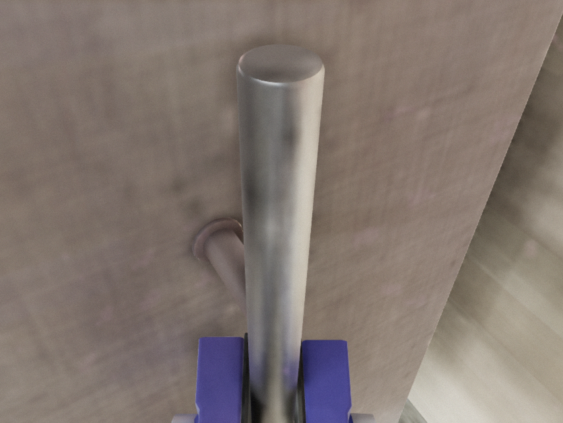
Point [406, 48] lies at roughly 103 millimetres from the camera.
For point [245, 184] versus point [477, 168], closer to the camera is point [245, 184].
A straight line from point [245, 184] to point [477, 168] would be 106 millimetres long.
The distance separating point [391, 111] and point [242, 355] is roughly 65 millimetres.
From the camera, point [523, 80] is more distant than point [391, 111] by 21 millimetres.
Point [242, 355] lies at roughly 111 millimetres from the camera.
Point [505, 105] sits 137 millimetres from the camera.
